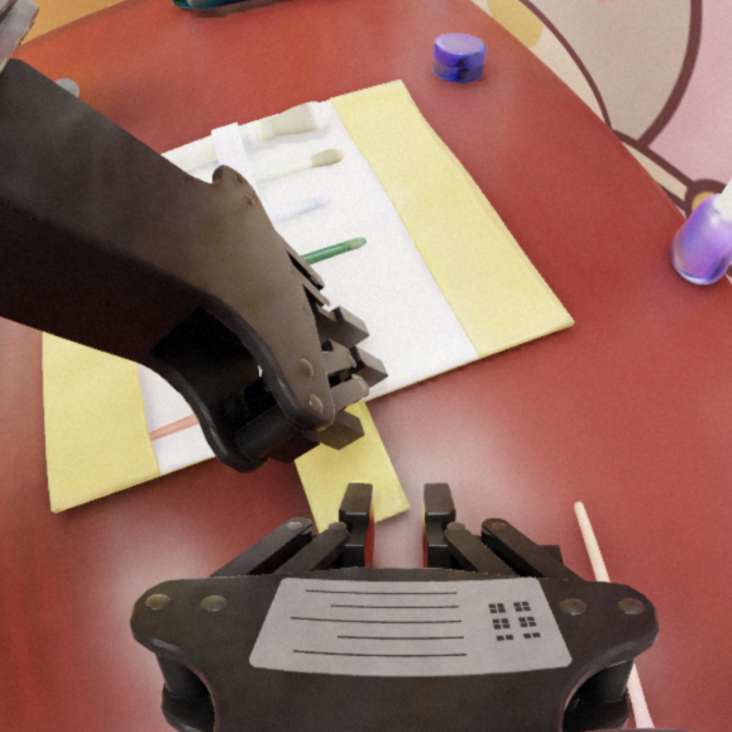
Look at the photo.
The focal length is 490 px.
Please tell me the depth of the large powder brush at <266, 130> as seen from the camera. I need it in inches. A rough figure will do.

9

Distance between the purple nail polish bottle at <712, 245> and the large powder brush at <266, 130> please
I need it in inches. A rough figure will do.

9

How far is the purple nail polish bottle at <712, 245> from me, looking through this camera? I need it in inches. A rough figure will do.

7

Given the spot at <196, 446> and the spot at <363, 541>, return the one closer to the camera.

spot at <363, 541>

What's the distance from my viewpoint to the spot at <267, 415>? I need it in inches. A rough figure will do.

4

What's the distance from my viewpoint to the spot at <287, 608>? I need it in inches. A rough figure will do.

3

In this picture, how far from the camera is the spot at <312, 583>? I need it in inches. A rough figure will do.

3

